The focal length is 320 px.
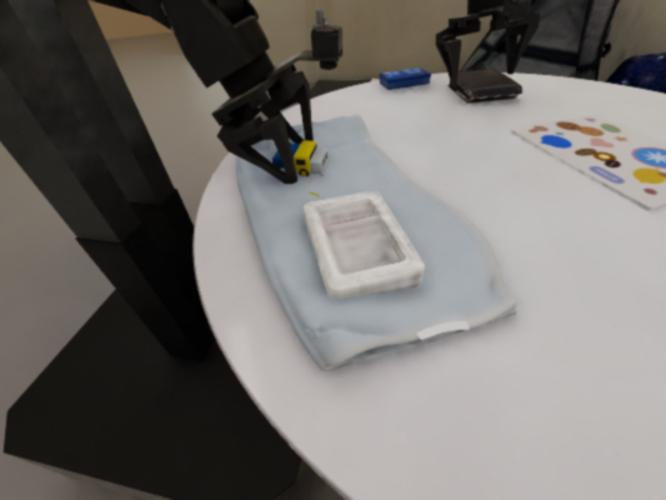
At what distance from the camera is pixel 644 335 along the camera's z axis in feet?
0.754

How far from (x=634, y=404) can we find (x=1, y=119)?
2.024 ft

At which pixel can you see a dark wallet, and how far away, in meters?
(489, 83), 0.560 meters

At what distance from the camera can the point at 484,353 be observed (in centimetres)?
22.7

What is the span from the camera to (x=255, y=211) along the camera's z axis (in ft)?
1.097

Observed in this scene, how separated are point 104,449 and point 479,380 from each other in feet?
2.290

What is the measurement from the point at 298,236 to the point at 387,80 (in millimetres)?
462

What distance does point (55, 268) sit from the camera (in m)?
1.323

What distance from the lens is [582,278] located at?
10.64 inches

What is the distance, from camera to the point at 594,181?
370 millimetres

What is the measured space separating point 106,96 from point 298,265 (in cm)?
36.8

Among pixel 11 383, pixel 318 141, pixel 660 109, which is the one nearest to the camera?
pixel 318 141

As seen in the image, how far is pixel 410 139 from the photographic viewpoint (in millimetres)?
471

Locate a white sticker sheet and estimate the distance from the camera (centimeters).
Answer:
(645, 168), 38.1 centimeters

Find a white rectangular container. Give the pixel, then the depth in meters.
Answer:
[360, 220], 0.290 meters

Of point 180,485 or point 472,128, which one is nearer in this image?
point 472,128

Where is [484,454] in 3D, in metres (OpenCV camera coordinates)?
(0.087, 0.117, 0.183)

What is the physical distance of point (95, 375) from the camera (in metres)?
0.701

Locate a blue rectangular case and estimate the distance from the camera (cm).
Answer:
(386, 79), 61.5 cm

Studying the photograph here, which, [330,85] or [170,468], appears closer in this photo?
[170,468]

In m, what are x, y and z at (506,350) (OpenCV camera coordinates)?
(0.123, 0.071, 0.228)
